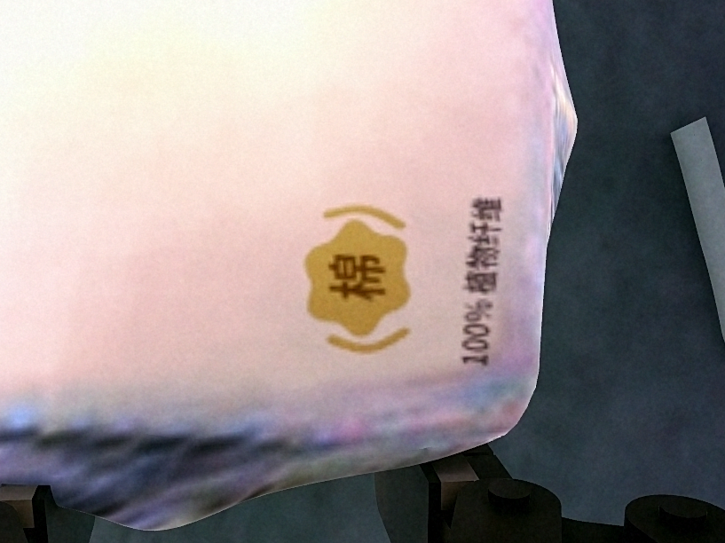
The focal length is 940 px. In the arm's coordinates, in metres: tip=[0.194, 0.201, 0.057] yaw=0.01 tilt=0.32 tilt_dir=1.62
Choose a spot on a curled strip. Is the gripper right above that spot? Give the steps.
Curled strip: pixel (694, 171)
Where the gripper would land: (233, 416)
Gap right in the picture ≈ 0.123 m
Gap up in the picture ≈ 0.059 m
Picture right, in the arm's axes = (cos(yaw), sin(yaw)) = (cos(0.01), sin(0.01)) = (1.000, 0.010)
Picture up, in the arm's axes = (-sin(yaw), cos(yaw)) = (-0.010, 1.000)
Move = gap right × picture right + gap up × picture up = 0.123 × (1.000, 0.010) + 0.059 × (-0.010, 1.000) = (0.122, 0.060) m
Target = tip + move = (0.194, 0.201) + (0.122, 0.060) = (0.316, 0.261) m
Distance to move = √(0.122² + 0.060²) = 0.136 m
Lined up (within 0.02 m)? 0.136 ≥ 0.02, so no
